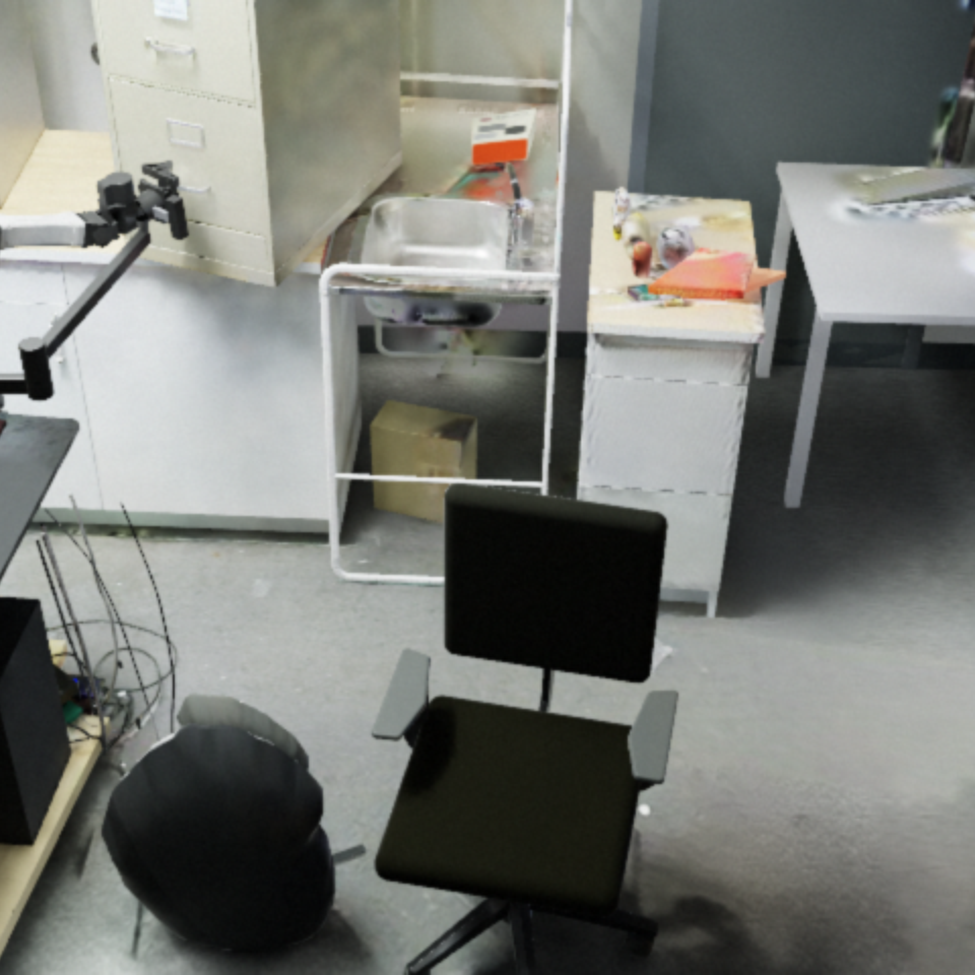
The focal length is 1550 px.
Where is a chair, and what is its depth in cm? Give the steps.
Position in the image: (575, 612)
Edge pixels: (373, 723), (670, 749)
Apparent span = sqrt((670 - 373)^2 + (749 - 723)^2) = 298 px
Real span: about 54.9 cm
Distance = focal length * real span / apparent span = 1550 * 54.9 / 298 = 285.6 cm
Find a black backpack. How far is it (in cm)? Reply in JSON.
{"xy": [200, 823], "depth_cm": 292.0}
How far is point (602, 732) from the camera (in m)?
3.051
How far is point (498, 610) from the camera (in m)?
3.001
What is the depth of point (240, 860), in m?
2.965
